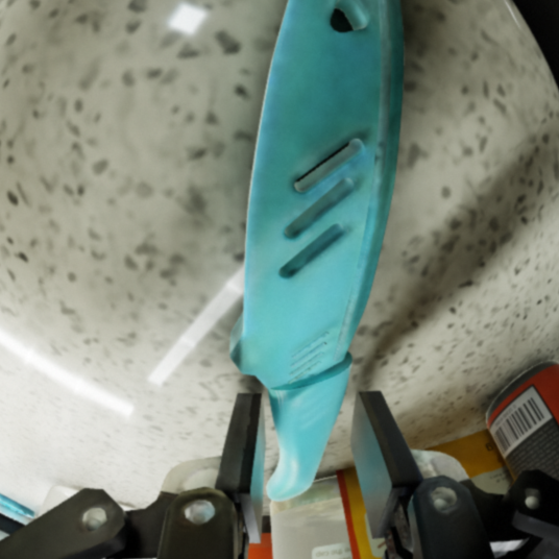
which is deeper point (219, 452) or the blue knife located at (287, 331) point (219, 452)
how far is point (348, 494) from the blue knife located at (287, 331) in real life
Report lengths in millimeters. approximately 113 millimeters
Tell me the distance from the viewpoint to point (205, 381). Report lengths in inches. approximately 3.1 inches
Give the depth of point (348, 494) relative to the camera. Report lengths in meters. approximately 0.113 meters
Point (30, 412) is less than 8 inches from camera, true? yes
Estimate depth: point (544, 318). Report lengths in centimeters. approximately 7.9 centimeters
